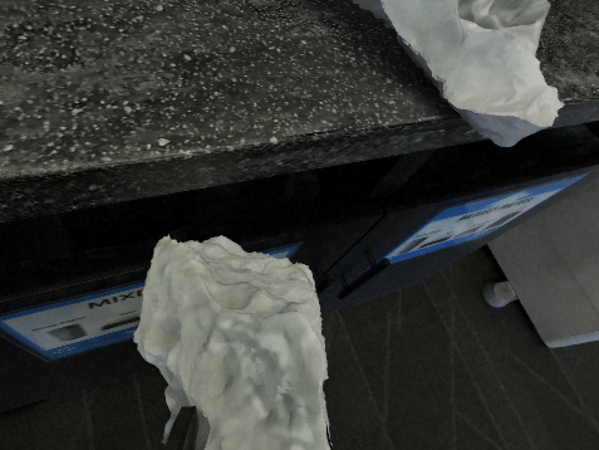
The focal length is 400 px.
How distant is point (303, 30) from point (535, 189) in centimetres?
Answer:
Just about 46.4cm.
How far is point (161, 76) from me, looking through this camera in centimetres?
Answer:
Maybe 20.6cm.
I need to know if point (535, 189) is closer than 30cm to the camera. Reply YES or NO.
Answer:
NO
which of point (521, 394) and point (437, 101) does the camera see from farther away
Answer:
Point (521, 394) is deeper.
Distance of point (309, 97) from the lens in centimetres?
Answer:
Depth: 23.0cm.
